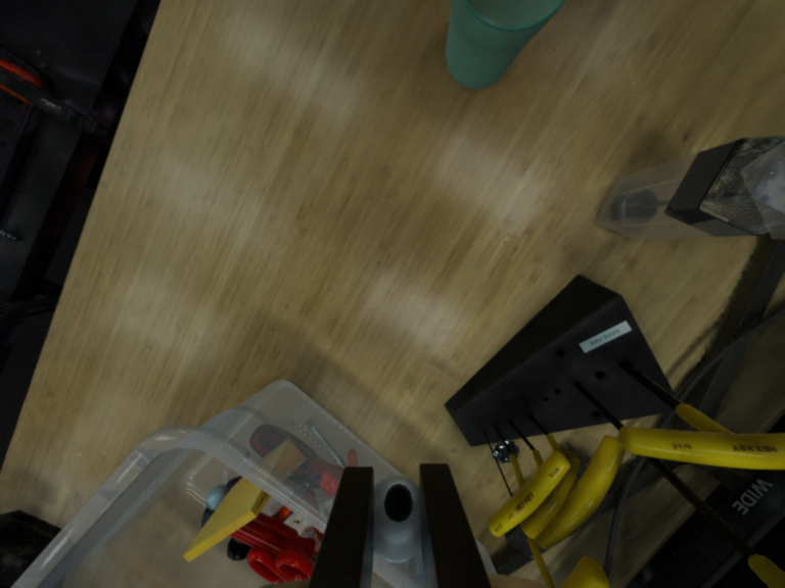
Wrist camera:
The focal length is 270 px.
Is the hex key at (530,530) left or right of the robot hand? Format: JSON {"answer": "right"}
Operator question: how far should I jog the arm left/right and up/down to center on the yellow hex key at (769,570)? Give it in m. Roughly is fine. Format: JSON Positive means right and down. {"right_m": 0.15, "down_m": 0.05}
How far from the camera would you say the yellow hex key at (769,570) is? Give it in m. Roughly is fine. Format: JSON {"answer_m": 0.10}
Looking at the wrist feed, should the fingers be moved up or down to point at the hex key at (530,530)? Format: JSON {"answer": "down"}
